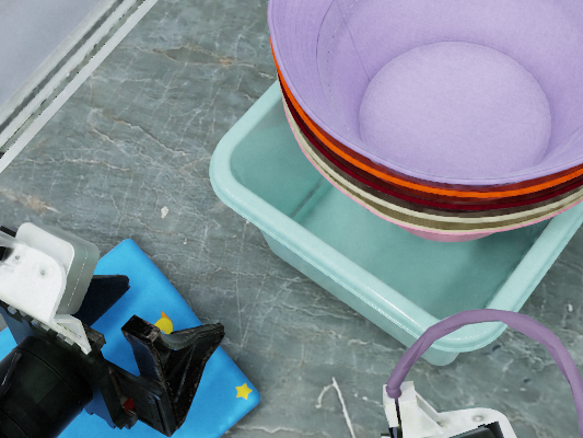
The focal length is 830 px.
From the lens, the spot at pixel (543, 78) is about 57.4 centimeters away.
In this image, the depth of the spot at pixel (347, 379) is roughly 62.5 centimeters.
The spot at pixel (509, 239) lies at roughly 65.9 centimeters from the camera.
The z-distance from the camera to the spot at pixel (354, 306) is 61.4 centimeters.
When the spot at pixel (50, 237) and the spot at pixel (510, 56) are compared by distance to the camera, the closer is the spot at pixel (50, 237).
